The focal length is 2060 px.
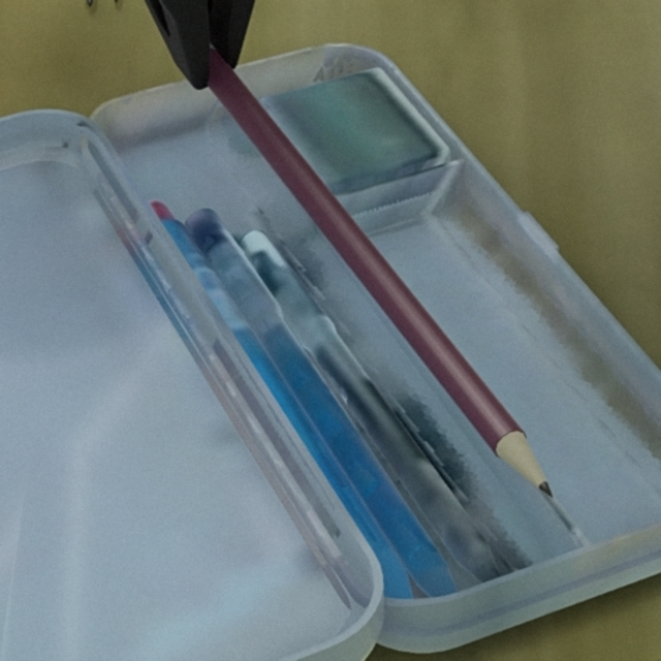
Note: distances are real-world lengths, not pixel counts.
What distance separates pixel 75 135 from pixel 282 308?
0.285ft

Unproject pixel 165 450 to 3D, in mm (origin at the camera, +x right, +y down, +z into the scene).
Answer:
(-38, 27, 469)

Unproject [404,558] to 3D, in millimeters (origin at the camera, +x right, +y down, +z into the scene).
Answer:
(16, 49, 445)

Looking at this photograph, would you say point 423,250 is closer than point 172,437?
No

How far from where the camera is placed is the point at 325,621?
42.9cm

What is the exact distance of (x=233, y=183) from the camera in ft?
1.829

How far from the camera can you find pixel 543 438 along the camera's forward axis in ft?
1.577

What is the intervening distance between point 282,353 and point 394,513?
0.193ft

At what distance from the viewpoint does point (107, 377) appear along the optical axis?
48.8 centimetres

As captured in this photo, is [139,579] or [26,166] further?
[26,166]

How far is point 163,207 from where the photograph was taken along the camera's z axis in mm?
533

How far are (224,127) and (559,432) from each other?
14.9 centimetres

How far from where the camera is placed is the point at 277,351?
493 mm

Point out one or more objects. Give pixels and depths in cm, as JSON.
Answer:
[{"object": "clear pen", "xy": [473, 552], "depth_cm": 44.3}, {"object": "maroon pencil", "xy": [491, 408], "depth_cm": 41.9}]

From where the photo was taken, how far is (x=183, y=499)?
0.457 metres

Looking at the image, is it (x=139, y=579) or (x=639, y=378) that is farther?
(x=639, y=378)

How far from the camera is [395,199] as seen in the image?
0.538 metres

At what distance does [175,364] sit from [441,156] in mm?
100
